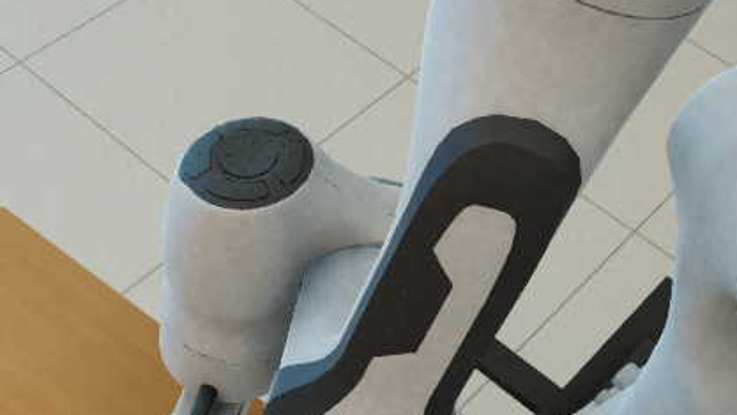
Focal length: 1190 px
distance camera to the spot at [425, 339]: 54 centimeters.
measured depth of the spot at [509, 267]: 51 centimeters.
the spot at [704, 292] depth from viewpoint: 71 centimeters.
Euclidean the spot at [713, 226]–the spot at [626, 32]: 25 centimeters.
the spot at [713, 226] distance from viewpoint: 68 centimeters.
